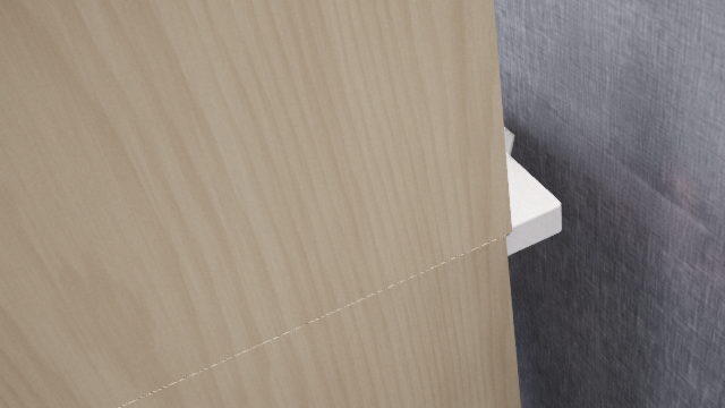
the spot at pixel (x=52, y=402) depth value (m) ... 0.355
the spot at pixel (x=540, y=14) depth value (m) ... 0.535
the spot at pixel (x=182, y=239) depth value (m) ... 0.338
